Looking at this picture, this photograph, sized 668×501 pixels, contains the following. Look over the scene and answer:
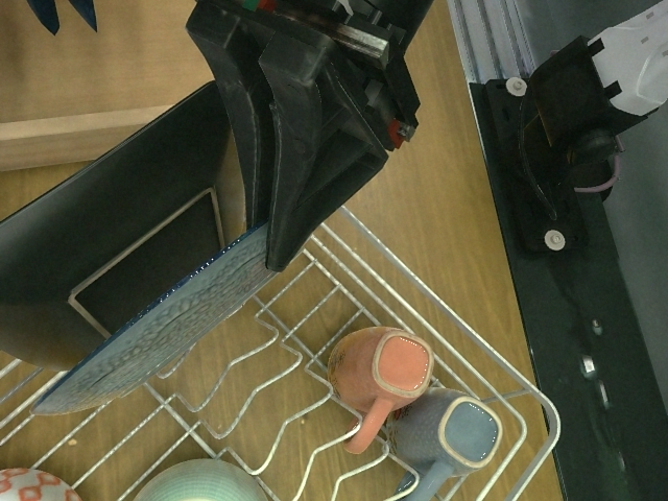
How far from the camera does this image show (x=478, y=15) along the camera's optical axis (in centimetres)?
63.4

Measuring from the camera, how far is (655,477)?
0.49 meters

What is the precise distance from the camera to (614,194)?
1.906 ft

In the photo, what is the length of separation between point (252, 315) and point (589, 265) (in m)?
0.35

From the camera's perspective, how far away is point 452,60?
60.5cm

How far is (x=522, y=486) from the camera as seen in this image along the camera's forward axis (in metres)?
0.35

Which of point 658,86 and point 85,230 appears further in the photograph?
point 658,86

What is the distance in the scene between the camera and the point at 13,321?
0.915ft

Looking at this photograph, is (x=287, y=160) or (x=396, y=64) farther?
(x=287, y=160)

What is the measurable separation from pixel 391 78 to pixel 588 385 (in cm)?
42.2

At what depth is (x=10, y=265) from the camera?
0.25 m

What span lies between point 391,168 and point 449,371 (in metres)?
0.22

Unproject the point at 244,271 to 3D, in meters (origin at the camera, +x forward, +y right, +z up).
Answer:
(0.250, -0.042, -0.010)

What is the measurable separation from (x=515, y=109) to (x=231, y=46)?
0.46 meters

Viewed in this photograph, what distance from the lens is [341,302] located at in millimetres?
493

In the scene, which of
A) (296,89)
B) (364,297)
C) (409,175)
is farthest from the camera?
(409,175)

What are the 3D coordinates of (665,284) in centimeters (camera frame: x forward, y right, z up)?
(55.6, 34.9, -3.6)
